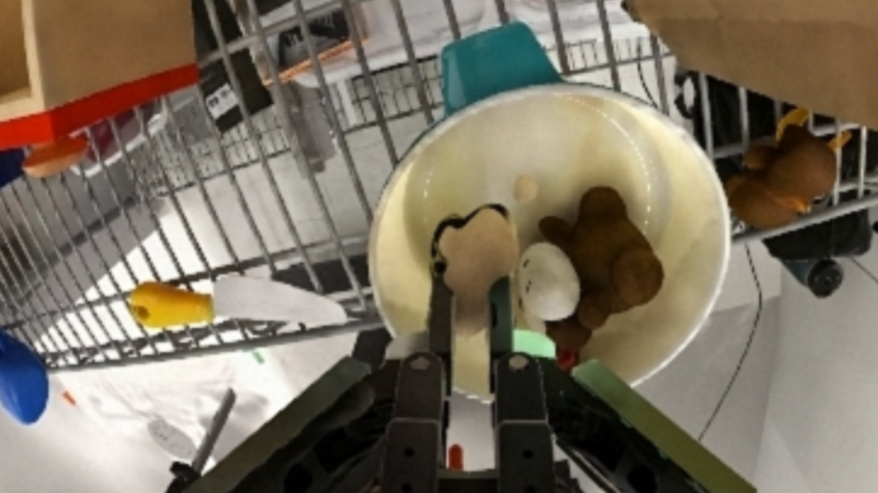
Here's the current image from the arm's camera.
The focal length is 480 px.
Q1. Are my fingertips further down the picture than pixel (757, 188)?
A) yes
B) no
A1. A)

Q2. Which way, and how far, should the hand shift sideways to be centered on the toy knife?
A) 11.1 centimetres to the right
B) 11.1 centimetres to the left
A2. B)

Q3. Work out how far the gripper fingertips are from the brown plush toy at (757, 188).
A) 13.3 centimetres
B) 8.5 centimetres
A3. A)

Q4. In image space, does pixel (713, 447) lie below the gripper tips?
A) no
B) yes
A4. B)

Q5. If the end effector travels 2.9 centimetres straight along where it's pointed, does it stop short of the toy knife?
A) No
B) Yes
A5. B)

